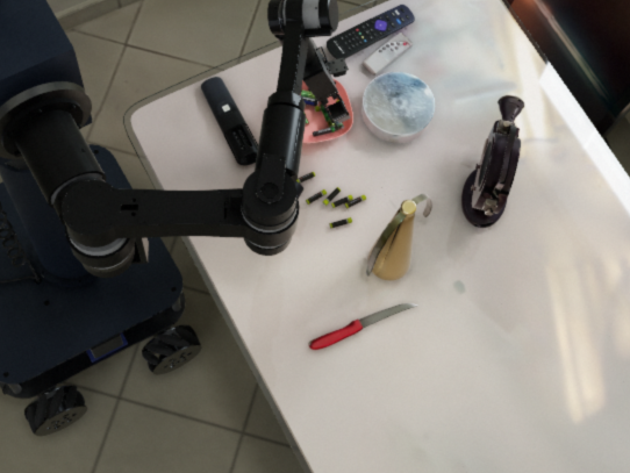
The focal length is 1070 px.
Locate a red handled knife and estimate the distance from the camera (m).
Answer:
[333,335], 1.916 m

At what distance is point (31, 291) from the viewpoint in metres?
2.484

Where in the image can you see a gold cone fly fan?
(387, 258)

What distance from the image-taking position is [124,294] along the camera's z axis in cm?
249.7

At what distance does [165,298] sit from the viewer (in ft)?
8.204

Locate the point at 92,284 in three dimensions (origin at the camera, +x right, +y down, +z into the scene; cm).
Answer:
(-52.3, 11.2, 250.1)

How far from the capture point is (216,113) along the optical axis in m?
2.064

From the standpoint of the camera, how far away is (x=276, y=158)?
1.464m

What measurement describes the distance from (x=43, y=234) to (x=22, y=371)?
1.186 feet

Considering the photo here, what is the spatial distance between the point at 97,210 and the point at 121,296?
104.4 centimetres

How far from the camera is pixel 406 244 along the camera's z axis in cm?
185.3

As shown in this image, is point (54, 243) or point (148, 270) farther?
point (148, 270)

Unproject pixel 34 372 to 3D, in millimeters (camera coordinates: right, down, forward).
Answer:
(-636, 308, 2411)

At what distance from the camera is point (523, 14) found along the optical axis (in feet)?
8.009

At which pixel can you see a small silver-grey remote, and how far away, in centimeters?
[379,61], 213.7 centimeters

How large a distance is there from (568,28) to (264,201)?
1167 mm

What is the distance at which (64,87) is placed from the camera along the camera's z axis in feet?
5.171

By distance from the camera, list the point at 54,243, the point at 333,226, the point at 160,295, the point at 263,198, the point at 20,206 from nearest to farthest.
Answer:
the point at 263,198 → the point at 333,226 → the point at 20,206 → the point at 54,243 → the point at 160,295

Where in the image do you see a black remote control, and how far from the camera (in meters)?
(235,128), 2.051 meters

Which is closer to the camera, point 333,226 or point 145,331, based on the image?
point 333,226

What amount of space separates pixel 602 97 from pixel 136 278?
1.137m
